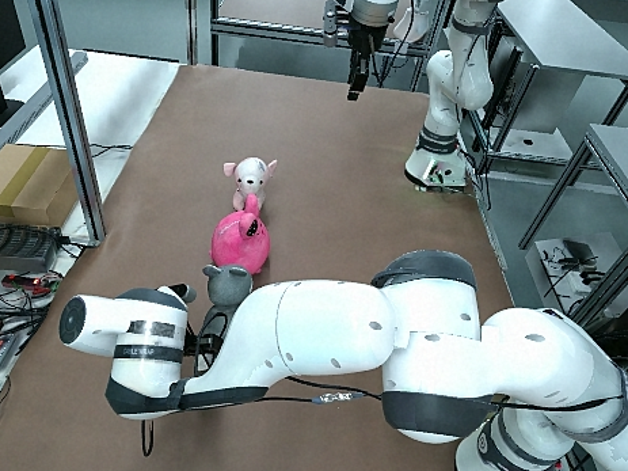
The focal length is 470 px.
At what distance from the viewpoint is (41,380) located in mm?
964

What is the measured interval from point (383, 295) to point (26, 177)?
3.961ft

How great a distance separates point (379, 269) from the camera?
1369mm

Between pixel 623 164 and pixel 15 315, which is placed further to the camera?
pixel 623 164

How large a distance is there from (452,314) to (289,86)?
182.6 centimetres

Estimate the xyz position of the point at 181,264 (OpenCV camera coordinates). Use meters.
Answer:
(-0.364, 0.078, 1.272)

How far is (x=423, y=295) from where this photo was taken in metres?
0.53

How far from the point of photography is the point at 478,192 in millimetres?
1738

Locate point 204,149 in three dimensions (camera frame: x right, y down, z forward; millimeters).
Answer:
(-396, -306, 1696)

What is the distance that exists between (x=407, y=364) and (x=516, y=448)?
1.421ft

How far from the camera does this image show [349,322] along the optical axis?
480 millimetres

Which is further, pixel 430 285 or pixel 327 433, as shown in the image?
pixel 327 433

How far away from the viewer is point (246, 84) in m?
2.12

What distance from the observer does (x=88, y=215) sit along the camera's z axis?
1212 mm

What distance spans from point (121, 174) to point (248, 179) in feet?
1.53

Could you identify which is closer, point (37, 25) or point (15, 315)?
point (37, 25)

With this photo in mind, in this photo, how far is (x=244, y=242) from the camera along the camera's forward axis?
3.918 ft
